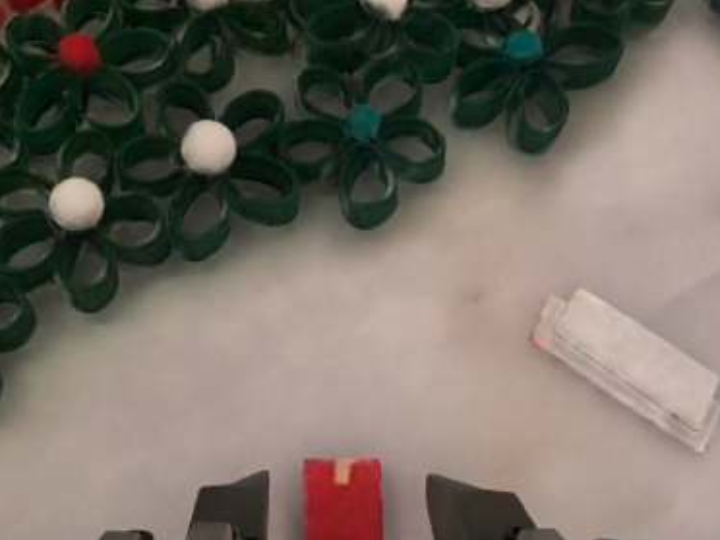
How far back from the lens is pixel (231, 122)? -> About 0.275m
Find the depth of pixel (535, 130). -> About 0.277m
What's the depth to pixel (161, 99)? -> About 0.271m
